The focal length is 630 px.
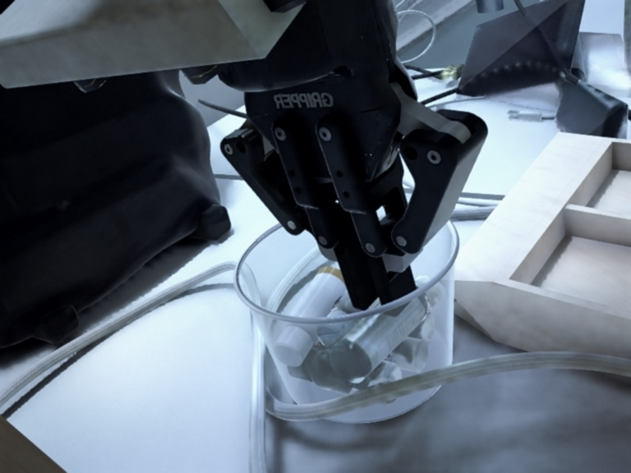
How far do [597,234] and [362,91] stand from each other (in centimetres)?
21.3

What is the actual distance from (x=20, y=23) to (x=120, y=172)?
0.29 metres

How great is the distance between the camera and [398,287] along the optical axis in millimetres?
300

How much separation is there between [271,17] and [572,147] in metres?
0.36

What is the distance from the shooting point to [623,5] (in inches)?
36.76

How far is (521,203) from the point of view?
400 mm

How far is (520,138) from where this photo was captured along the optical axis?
0.59 meters

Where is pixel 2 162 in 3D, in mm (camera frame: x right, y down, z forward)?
(-212, -50, 429)

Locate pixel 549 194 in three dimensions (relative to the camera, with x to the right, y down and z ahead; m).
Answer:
(0.146, -0.026, 0.396)

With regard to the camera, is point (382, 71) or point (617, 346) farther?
point (617, 346)

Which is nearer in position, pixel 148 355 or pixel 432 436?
pixel 432 436

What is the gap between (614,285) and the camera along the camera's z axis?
0.34 m

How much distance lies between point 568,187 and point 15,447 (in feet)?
1.16

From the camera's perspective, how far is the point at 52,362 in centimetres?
40.6

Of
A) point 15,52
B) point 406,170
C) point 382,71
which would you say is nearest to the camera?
point 15,52

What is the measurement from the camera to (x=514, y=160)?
0.55 meters

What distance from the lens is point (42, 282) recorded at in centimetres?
42.6
